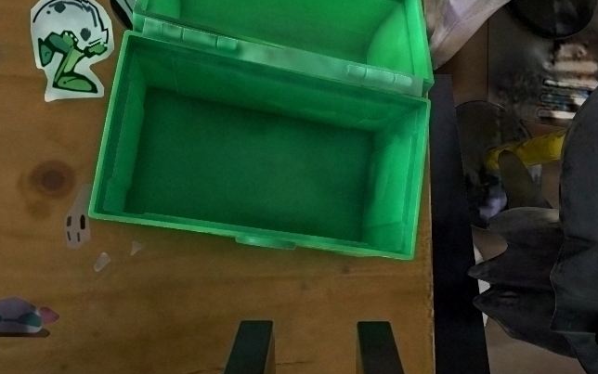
Depth reading at the spot at pixel column 488, row 311?
1. 30.3 inches 2. 14.6 inches
1. 30.3 inches
Depth-wise, the spot at pixel column 450, row 197 or the spot at pixel column 362, row 58: which comes first?
1. the spot at pixel column 450, row 197 2. the spot at pixel column 362, row 58
2. the spot at pixel column 362, row 58
Can you tell how far the green box at column 253, row 103 is from the camera?
1. 19.9 inches 2. 10.2 inches
2. 10.2 inches
In this picture, how far from the camera is the spot at pixel column 555, row 248?
1. 12.3 inches 2. 58.6 inches 3. 127.7 inches 4. 26.9 inches
4. 26.9 inches
Can you tell how much farther the camera is from the spot at pixel column 527, row 188 than from the spot at pixel column 400, row 270?
1. 51.7 inches 2. 29.6 inches
2. 29.6 inches
Given 100 inches, is the spot at pixel column 476, row 143 nearer the camera than that?
1. No 2. Yes
2. Yes
Give an estimate of the distance between the green box at column 253, row 103 and the spot at pixel column 400, row 270.
1. 4.9 inches 2. 8.2 inches
1. 4.9 inches
